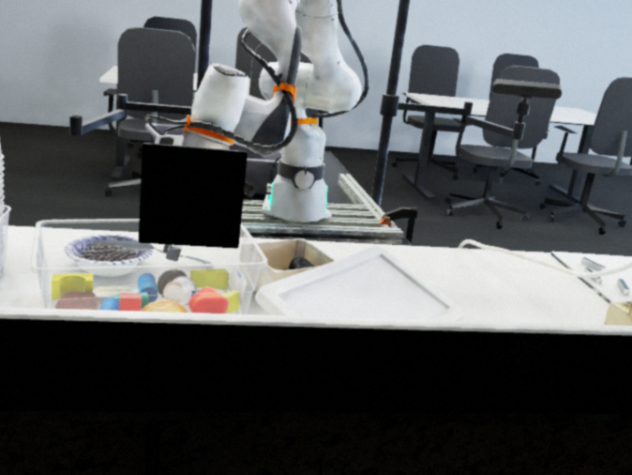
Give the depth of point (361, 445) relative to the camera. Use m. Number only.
0.940
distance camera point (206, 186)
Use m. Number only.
0.754
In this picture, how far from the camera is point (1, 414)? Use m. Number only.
0.802
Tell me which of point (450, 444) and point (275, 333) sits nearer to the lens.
point (275, 333)
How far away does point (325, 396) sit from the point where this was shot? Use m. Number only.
0.865
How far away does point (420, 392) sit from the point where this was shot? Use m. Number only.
0.886
